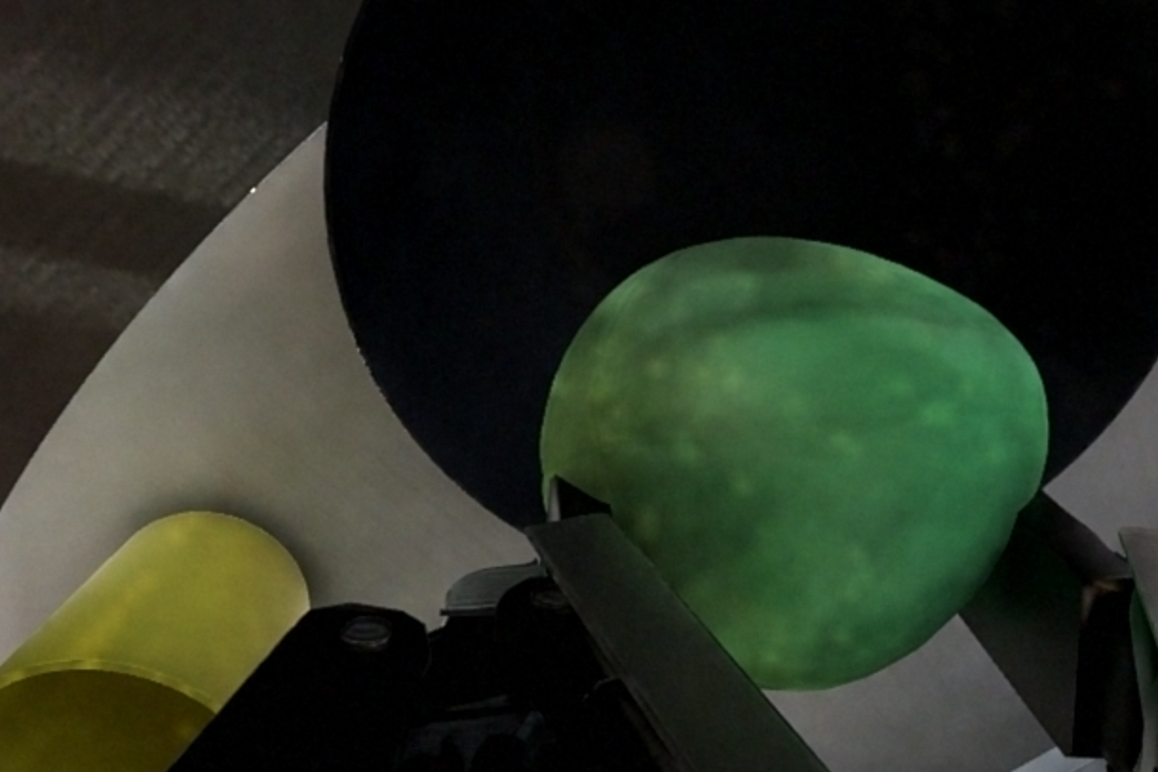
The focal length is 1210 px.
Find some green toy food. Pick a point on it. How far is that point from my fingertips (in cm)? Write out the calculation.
Where the fingertips would meet: pixel (774, 516), depth ≈ 17.1 cm
Green toy food: pixel (833, 485), depth ≈ 13.6 cm
Ahead = object depth - fingertip depth = 13.6 - 17.1 = -3.5 cm
Right of the fingertips ≈ 0.0 cm
Down from the fingertips ≈ -0.8 cm
Straight-line distance = √(ahead² + right² + down²) = √((-3.5)² + 0.0² + (-0.8)²) = 3.6 cm
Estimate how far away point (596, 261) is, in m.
0.300
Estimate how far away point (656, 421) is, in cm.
13.8
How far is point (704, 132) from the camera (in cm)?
28.7
